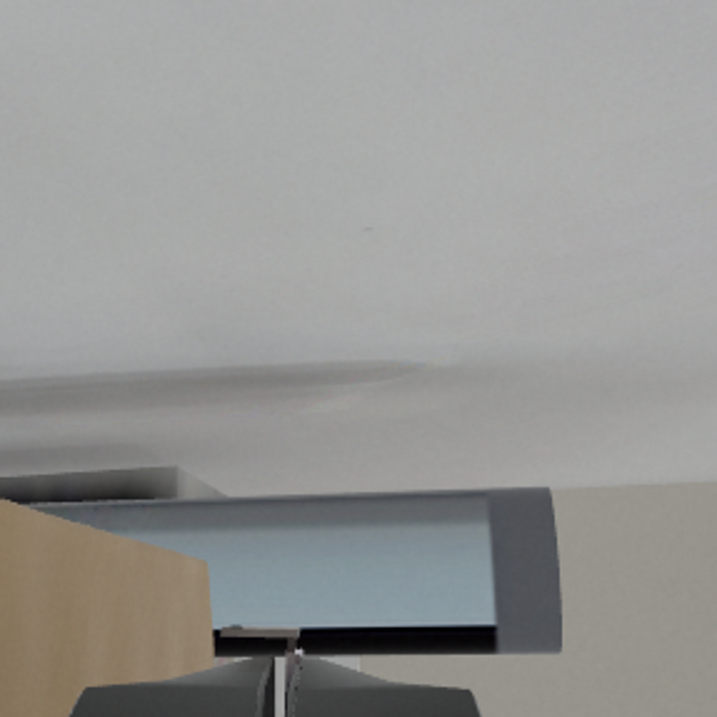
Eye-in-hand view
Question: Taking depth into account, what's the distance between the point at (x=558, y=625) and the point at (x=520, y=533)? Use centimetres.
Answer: They're about 8.1 centimetres apart.

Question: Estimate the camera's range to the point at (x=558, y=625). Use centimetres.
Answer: Maybe 116.3 centimetres.

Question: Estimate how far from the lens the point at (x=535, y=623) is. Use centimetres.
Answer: 116.4 centimetres.

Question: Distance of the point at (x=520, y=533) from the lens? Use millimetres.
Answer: Depth: 1169 millimetres.

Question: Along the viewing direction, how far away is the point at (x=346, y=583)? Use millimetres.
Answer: About 1182 millimetres from the camera.

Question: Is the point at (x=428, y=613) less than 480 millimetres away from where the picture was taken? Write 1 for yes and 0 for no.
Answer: 0

